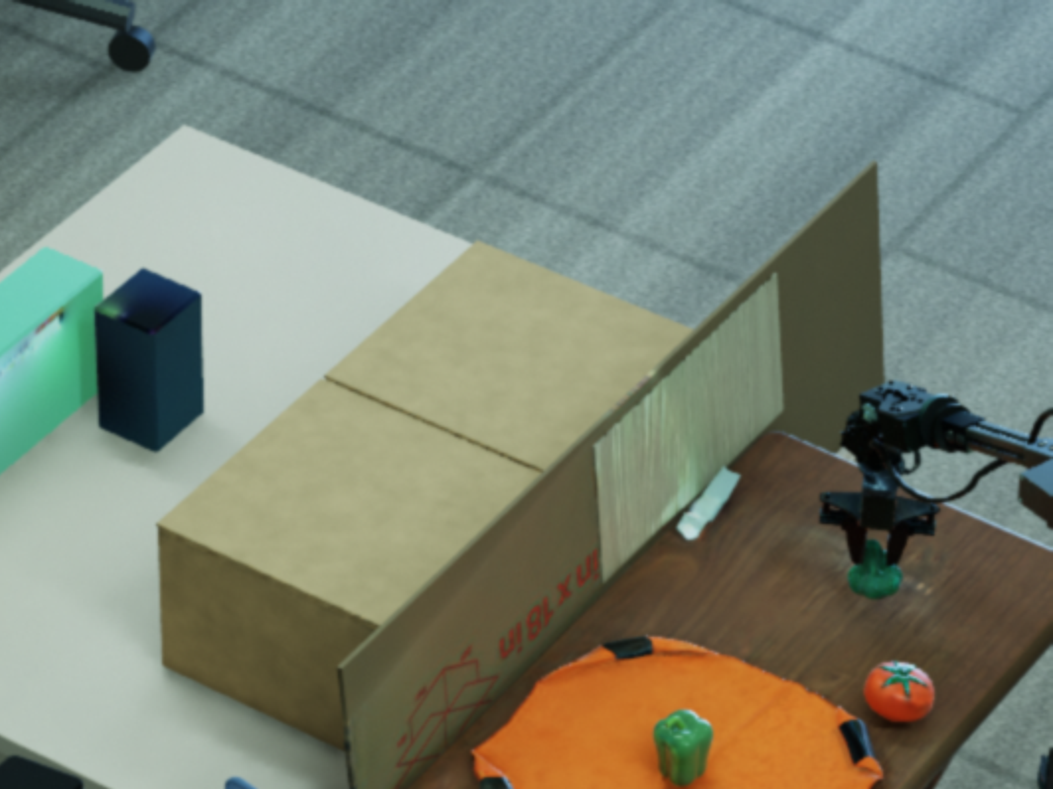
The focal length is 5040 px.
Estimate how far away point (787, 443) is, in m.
4.577
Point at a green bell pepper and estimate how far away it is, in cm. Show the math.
Position in the image: (678, 746)
Opposite edges: (656, 748), (711, 748)
Span in the image = 711 - 656 = 55 px
True span ≈ 4.6 cm
Depth = focal length × true span / span in the image = 5040 × 4.6 / 55 = 421.5 cm
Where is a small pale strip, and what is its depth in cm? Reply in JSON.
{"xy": [698, 517], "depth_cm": 448.7}
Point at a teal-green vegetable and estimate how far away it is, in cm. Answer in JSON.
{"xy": [890, 580], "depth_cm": 432.8}
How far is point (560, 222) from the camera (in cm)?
611.7
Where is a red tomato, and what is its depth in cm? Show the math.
Position in the image: (897, 699)
Opposite edges: (865, 684), (933, 699)
Span in the image = √((933 - 865)² + (699 - 684)²) = 70 px
True span ≈ 5.9 cm
Depth = focal length × true span / span in the image = 5040 × 5.9 / 70 = 424.8 cm
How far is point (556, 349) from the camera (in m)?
4.594
